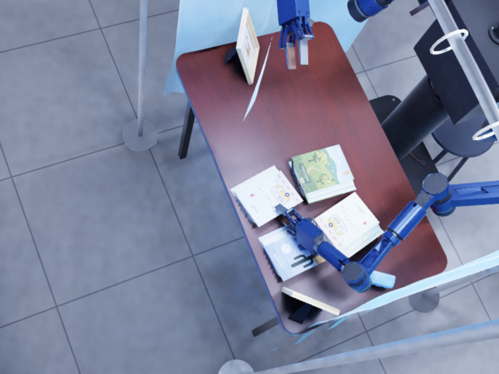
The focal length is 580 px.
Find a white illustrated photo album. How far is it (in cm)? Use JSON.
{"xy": [252, 201], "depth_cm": 186.1}
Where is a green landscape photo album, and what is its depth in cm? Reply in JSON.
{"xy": [327, 173], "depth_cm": 191.1}
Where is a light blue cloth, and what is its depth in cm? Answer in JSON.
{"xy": [480, 264], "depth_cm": 103.2}
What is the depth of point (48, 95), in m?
2.644
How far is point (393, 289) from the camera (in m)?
1.899
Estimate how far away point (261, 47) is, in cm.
207.1
